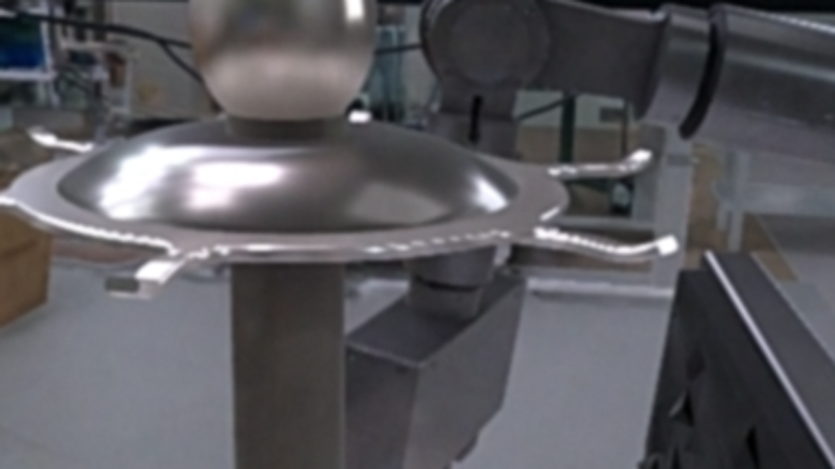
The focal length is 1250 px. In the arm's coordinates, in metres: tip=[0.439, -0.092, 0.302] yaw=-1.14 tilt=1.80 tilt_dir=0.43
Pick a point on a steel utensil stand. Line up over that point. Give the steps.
Steel utensil stand: at (280, 186)
Where the gripper would land: below the image
Gap right in the image ≈ -0.002 m
Gap up in the image ≈ 0.074 m
Image right, in the arm's axes = (cos(yaw), sin(yaw)) = (cos(-1.14), sin(-1.14)) = (0.418, -0.909)
Image up, in the arm's axes = (-sin(yaw), cos(yaw)) = (0.909, 0.418)
Move = gap right × image right + gap up × image up = -0.002 × (0.418, -0.909) + 0.074 × (0.909, 0.418) = (0.066, 0.033) m
Target = tip + move = (0.439, -0.092) + (0.066, 0.033) = (0.505, -0.059) m
Length of the move = √(0.066² + 0.033²) = 0.074 m
Lined up to begin with (within 0.02 m)? 0.074 ≥ 0.02, so no
